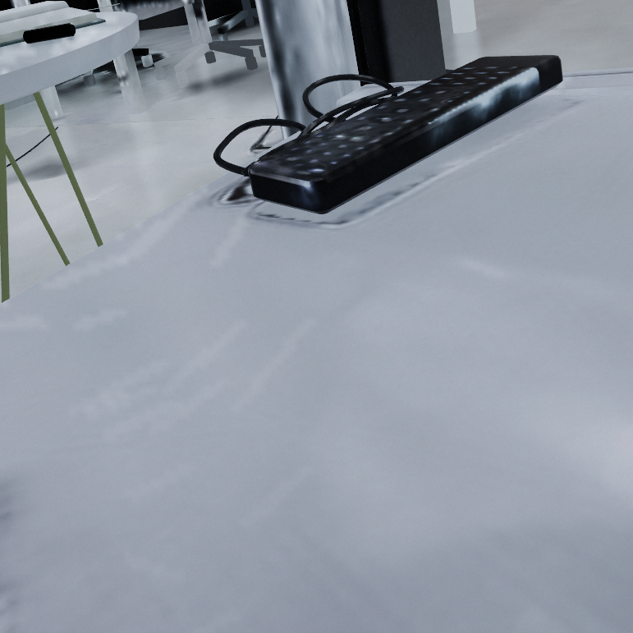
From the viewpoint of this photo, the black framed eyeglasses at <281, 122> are 44.7 centimeters away.
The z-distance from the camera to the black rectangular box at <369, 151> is 37.2 centimeters.
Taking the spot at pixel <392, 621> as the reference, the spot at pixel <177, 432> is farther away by 7.1 centimeters.
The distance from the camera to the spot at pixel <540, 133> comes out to 41.3 centimeters.
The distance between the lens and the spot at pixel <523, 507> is 18.4 centimeters.
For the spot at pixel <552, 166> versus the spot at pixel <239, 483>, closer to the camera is the spot at pixel <239, 483>.
